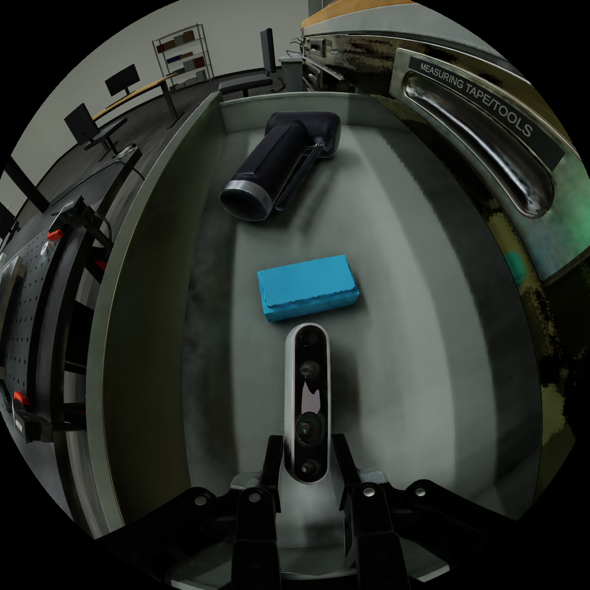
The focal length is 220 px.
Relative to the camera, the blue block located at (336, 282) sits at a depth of 139 mm.
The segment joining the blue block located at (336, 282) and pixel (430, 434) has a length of 134 mm.
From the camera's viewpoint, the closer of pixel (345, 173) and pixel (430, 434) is pixel (430, 434).
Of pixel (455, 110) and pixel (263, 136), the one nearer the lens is pixel (455, 110).
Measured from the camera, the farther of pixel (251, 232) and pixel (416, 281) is pixel (251, 232).
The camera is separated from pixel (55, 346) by 117 mm.
